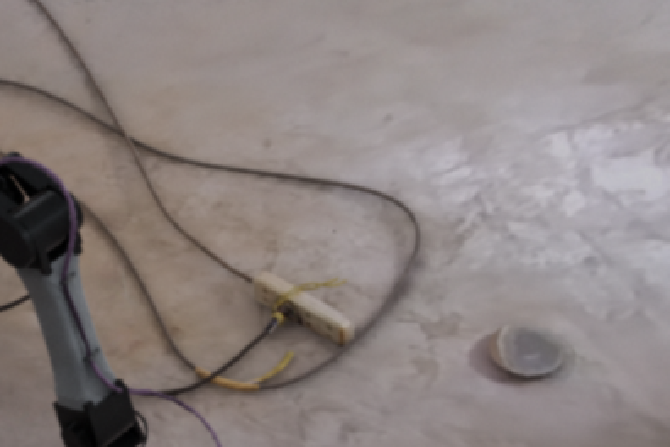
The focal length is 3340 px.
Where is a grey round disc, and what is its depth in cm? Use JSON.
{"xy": [542, 349], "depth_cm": 425.5}
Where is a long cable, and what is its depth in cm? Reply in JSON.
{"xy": [166, 154], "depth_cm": 458.4}
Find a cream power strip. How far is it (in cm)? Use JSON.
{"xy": [325, 317], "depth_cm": 427.0}
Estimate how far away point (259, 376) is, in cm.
423.8
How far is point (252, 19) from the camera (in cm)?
483.8
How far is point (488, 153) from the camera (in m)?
4.586
